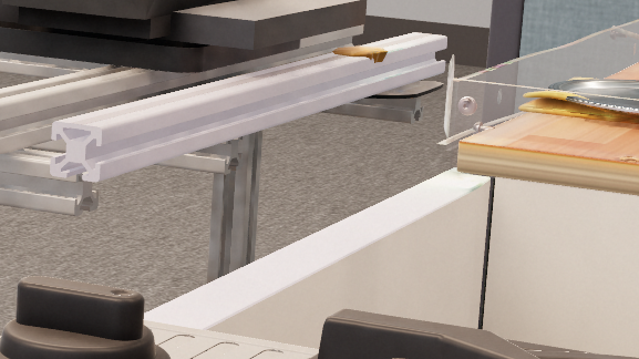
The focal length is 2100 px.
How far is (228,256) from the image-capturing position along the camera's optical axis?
3.679 ft

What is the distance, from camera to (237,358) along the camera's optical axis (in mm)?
408

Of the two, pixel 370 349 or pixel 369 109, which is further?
pixel 369 109

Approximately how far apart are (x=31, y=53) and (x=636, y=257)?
29.9 centimetres

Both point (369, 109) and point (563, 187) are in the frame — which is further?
point (369, 109)

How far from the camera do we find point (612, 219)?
2.459 feet

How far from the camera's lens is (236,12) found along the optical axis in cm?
90.1

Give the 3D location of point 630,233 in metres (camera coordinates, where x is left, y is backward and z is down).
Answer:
(-0.111, -0.748, 0.019)

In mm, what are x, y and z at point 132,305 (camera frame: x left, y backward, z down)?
(32, -358, 21)

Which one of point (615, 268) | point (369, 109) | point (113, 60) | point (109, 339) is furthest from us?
point (369, 109)

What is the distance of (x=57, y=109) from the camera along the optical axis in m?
0.829

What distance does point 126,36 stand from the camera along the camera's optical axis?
875 mm

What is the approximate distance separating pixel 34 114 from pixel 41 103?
0.010 meters

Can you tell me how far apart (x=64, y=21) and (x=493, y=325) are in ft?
0.779

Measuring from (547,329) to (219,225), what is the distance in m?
0.376

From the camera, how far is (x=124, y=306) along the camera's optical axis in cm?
35.8

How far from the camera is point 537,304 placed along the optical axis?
764 mm
